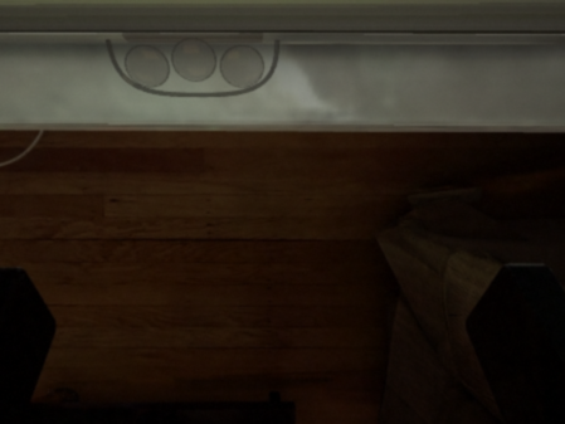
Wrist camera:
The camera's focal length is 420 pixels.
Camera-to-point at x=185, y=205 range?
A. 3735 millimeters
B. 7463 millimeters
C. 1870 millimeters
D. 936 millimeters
D
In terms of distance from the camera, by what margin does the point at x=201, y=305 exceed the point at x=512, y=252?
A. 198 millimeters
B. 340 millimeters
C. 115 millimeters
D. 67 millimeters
B
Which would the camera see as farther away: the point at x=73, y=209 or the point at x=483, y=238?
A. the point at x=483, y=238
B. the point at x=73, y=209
B
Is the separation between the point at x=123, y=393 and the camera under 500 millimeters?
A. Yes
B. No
B
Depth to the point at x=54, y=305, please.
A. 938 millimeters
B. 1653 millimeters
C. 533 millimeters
A
